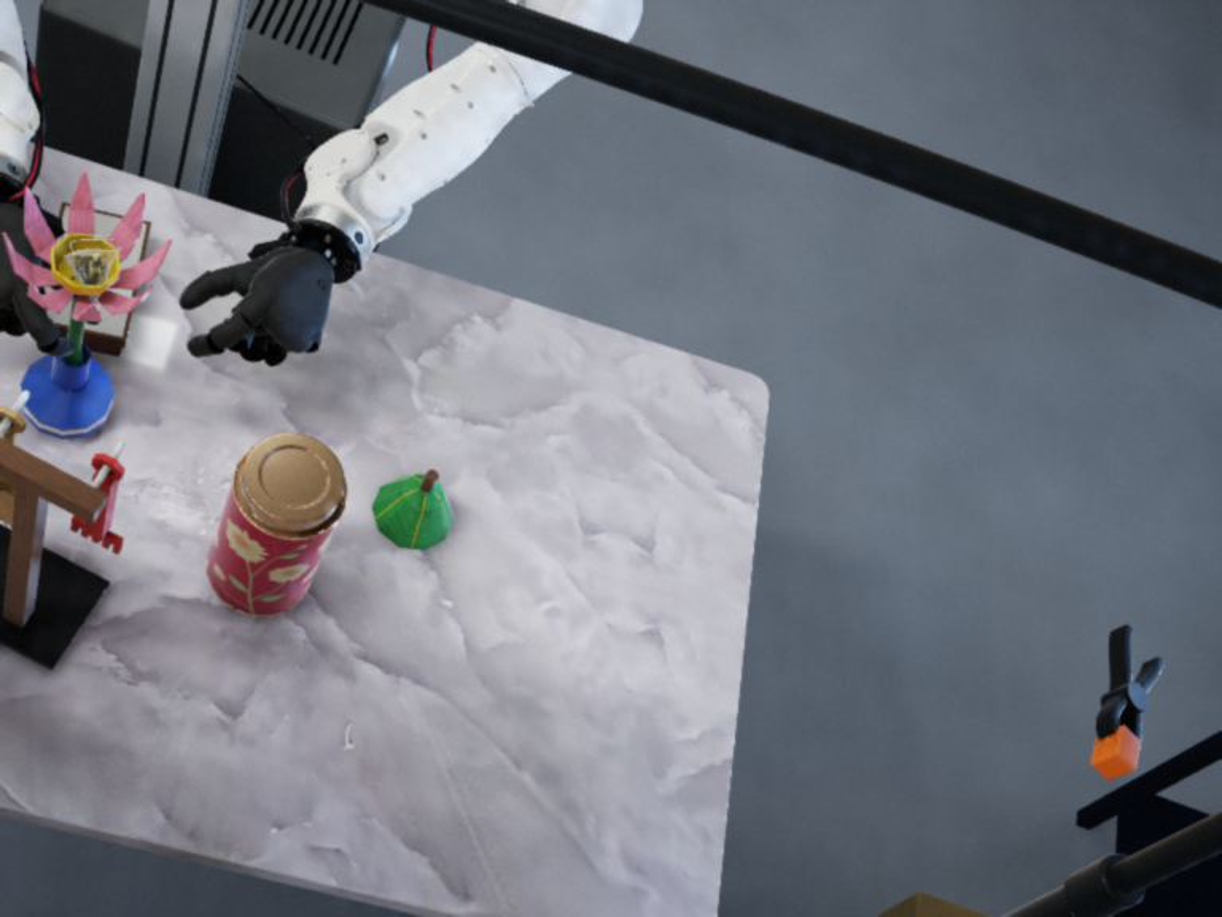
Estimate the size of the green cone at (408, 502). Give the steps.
Physical size ≈ 7.9 cm
Edge pixels: (401, 476), (423, 550)
Size in the image = sqrt((423 - 401)^2 + (550 - 476)^2) = 77 px
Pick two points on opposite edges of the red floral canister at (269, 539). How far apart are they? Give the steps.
Physical size ≈ 10.1 cm
Edge pixels: (218, 522), (322, 557)
Size in the image = sqrt((322 - 218)^2 + (557 - 522)^2) = 110 px
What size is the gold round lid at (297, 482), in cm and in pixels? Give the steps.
Physical size ≈ 9.2 cm
Edge pixels: (240, 482), (345, 482)
Size in the image = 345 - 240 = 105 px
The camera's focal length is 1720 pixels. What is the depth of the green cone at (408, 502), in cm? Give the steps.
Depth = focal length * physical size / size in the image = 1720 * 7.9 / 77 = 176.5 cm
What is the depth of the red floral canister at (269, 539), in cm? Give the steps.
Depth = focal length * physical size / size in the image = 1720 * 10.1 / 110 = 157.9 cm
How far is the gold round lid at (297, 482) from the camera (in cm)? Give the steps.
Depth = focal length * physical size / size in the image = 1720 * 9.2 / 105 = 150.7 cm
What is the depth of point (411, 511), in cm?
171.9
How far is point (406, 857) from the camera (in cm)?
158.9
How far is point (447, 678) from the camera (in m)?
1.690
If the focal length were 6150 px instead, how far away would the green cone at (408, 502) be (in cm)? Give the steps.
Depth = focal length * physical size / size in the image = 6150 * 7.9 / 77 = 631.0 cm
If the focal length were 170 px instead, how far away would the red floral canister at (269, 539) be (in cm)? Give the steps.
Depth = focal length * physical size / size in the image = 170 * 10.1 / 110 = 15.6 cm
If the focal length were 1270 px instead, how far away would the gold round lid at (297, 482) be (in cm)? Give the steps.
Depth = focal length * physical size / size in the image = 1270 * 9.2 / 105 = 111.3 cm
